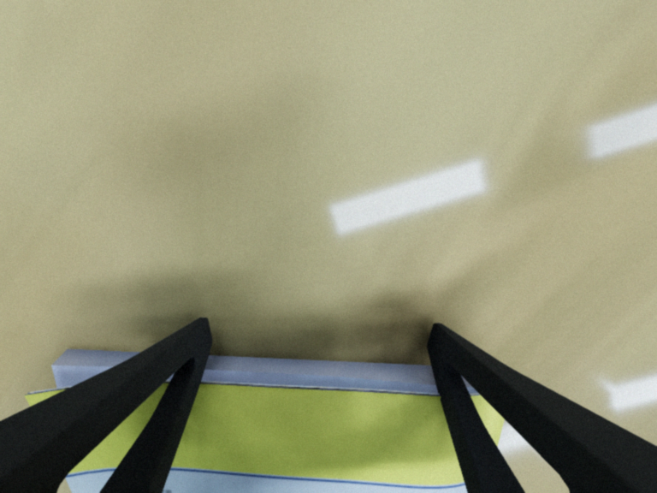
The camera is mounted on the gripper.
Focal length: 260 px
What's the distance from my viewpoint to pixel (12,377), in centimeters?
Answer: 12.0 cm.
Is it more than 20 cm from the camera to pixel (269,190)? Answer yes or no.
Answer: No.
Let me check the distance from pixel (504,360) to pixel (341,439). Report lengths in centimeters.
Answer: 7.8 cm.
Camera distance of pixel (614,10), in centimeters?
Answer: 8.4 cm.
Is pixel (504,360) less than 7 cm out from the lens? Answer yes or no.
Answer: No.
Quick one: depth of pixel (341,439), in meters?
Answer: 0.106 m.
